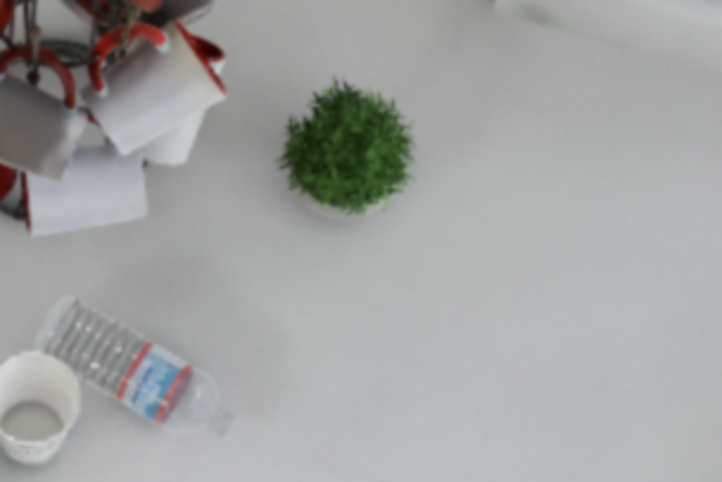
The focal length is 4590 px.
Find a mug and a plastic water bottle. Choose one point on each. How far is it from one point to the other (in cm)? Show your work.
Mug: at (138, 96), depth ≈ 407.0 cm
Plastic water bottle: at (165, 376), depth ≈ 421.4 cm
Gap in the image plane ≈ 24.9 cm
Depth gap = 421.4 - 407.0 = 14.4 cm
Straight-line distance = sqrt(gap in the image plane^2 + depth gap^2) = sqrt(24.9^2 + 14.4^2) = 28.8 cm
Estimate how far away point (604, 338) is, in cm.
431.0
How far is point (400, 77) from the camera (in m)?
4.392
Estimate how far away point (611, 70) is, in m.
4.402
